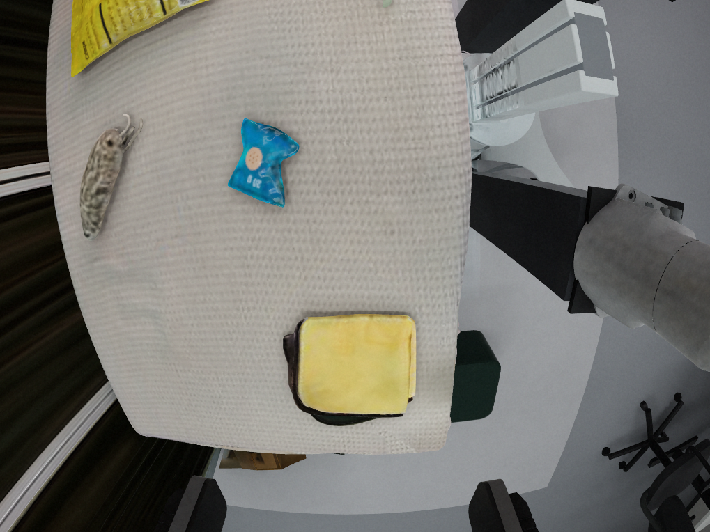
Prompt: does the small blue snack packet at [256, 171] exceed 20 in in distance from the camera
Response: no

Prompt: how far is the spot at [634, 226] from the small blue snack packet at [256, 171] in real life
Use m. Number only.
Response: 0.424

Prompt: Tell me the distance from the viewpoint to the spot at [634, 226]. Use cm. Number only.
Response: 28.2

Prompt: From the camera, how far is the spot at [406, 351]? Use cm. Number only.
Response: 39.4

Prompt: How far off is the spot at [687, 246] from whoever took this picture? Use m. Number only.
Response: 0.209

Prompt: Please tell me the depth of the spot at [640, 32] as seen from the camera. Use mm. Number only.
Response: 755

